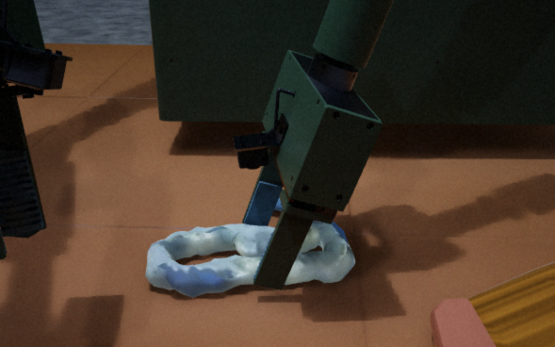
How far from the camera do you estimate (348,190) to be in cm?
40.4

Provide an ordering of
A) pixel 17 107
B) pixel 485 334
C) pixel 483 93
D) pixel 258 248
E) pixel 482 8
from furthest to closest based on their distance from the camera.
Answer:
1. pixel 483 93
2. pixel 482 8
3. pixel 258 248
4. pixel 485 334
5. pixel 17 107

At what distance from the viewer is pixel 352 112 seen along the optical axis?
384 mm

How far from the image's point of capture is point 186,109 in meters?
0.700

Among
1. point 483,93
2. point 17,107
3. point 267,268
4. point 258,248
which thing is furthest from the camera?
point 483,93

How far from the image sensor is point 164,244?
1.640ft

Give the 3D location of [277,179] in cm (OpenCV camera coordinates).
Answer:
(0.0, 0.6, 53.1)

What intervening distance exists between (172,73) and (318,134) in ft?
1.138

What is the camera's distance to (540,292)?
42.2 cm

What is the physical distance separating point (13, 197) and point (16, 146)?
0.097 feet

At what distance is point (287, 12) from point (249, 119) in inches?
5.33

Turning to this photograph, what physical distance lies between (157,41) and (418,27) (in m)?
0.298

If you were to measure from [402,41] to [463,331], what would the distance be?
0.374 meters

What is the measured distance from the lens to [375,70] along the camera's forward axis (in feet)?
2.215

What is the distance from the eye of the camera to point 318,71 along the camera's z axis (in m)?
0.432

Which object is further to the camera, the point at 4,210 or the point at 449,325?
the point at 449,325

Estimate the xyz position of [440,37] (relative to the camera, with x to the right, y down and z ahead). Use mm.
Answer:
(186, -155, 657)

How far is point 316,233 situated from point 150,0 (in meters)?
0.329

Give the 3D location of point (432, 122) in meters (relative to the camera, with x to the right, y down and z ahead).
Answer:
(0.189, -0.062, 0.702)

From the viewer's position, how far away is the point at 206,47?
26.26 inches

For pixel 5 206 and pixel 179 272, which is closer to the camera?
pixel 5 206

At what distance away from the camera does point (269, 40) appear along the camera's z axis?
662mm

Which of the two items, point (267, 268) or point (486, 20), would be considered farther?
point (486, 20)
